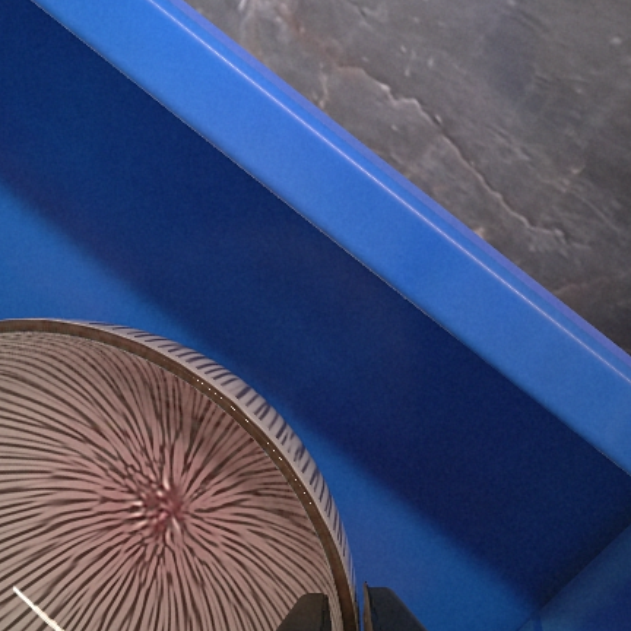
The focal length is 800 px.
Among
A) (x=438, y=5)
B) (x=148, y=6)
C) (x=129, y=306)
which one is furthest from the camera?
(x=129, y=306)

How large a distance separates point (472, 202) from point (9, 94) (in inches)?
4.84

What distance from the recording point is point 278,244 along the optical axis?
205 mm

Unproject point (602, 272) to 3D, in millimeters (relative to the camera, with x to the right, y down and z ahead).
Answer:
(73, -11, 204)

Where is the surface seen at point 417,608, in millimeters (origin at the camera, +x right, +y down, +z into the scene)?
(28, 81, 222)

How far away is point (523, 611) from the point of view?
0.216 m

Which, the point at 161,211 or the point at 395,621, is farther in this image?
the point at 161,211

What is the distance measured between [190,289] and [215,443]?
46 mm

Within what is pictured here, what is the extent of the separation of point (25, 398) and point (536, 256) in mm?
129

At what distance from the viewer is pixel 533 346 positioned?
109mm

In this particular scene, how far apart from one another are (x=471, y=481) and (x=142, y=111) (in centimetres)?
12.8

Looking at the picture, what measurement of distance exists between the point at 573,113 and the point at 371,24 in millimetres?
54

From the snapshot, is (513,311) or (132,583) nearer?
(513,311)

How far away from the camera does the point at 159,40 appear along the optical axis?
10.8cm

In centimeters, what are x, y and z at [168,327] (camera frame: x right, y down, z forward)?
(-3.9, 0.3, 21.6)

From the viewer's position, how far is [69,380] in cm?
18.0

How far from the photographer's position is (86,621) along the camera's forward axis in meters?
0.198

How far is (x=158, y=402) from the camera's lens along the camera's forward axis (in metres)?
0.184

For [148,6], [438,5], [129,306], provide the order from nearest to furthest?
[148,6] < [438,5] < [129,306]

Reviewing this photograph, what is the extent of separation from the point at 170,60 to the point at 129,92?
101mm

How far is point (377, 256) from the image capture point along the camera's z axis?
110 millimetres

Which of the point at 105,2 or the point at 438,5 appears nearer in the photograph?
the point at 105,2

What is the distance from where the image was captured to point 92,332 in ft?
0.454
